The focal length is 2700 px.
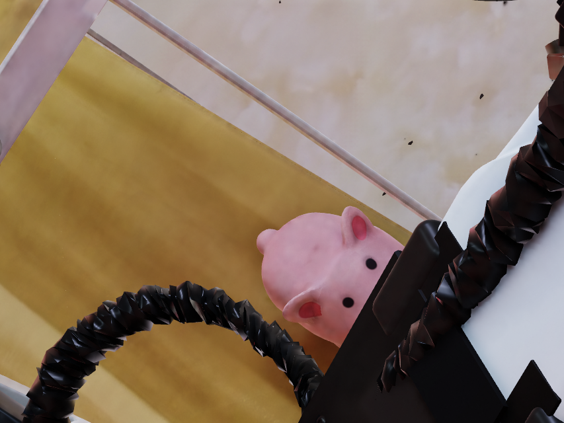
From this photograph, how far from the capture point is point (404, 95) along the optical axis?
990 millimetres

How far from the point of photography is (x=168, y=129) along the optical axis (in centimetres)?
79.2

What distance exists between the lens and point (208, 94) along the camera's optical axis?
1075mm

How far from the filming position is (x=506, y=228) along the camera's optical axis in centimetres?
42.0

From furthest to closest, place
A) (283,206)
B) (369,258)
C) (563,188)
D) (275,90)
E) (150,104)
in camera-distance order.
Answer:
(275,90) → (150,104) → (283,206) → (369,258) → (563,188)

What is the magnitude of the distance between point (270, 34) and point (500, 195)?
0.649 metres

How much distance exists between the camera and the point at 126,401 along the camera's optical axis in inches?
29.38

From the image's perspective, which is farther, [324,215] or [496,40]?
[496,40]

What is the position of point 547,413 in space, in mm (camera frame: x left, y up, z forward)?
(-40, -31, 409)

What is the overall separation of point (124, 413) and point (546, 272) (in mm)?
341

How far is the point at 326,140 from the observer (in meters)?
0.578

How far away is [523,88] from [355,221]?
28.6cm

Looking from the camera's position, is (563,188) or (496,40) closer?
(563,188)

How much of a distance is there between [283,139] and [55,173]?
0.715ft

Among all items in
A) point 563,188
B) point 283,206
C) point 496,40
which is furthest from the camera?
point 496,40

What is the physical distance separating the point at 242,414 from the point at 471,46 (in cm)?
30.0

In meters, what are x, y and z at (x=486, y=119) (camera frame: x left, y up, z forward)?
(-0.072, 0.033, 0.952)

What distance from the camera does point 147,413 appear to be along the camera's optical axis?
73.8cm

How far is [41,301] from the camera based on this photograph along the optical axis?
796 millimetres

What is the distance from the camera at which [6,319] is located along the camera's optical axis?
80.4 centimetres

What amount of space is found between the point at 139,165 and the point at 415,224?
0.183m

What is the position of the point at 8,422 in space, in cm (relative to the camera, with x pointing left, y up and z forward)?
(5.5, -4.2, 54.0)

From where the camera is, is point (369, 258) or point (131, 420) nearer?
point (369, 258)
